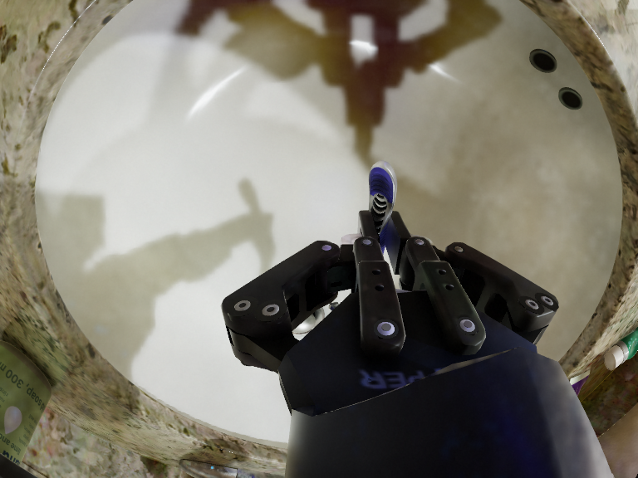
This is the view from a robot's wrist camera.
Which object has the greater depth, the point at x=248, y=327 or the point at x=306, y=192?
The point at x=306, y=192 is farther.
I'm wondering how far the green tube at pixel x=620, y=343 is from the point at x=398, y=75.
I get 353 mm.
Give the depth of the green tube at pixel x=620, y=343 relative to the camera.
167 mm.
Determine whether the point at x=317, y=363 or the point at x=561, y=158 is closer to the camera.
The point at x=317, y=363.
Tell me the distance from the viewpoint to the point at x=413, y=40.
Estimated at 123 mm.
